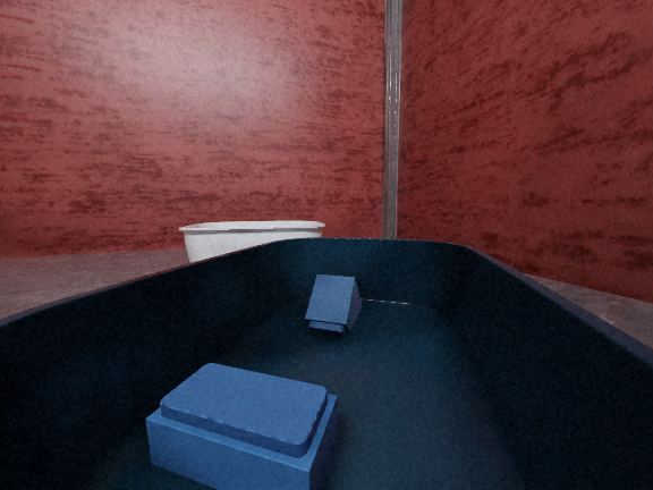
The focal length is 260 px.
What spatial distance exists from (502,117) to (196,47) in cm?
67.0

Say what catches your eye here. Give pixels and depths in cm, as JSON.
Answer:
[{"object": "blue long toy brick", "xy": [218, 438], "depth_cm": 8.5}]

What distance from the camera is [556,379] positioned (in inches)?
3.03

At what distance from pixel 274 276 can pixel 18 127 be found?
707 millimetres

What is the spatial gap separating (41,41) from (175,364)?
0.784 m

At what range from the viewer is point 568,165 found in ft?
1.227

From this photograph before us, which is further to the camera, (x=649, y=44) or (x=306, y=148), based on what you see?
(x=306, y=148)

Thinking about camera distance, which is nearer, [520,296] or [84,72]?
[520,296]

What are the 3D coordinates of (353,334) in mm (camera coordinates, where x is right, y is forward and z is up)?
(21, 192, -67)

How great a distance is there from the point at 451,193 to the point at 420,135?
0.645 ft

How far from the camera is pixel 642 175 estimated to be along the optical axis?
30.7 centimetres

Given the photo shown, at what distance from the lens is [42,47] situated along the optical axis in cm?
51.6

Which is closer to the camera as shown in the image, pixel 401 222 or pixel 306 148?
pixel 306 148

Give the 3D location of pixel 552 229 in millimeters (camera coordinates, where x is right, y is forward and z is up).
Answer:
(352, 399, 24)

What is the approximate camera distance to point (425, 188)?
26.22 inches

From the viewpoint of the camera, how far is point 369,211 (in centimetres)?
79.9

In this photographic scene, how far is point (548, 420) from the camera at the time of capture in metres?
0.078

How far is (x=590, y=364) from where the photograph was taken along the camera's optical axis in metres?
0.064
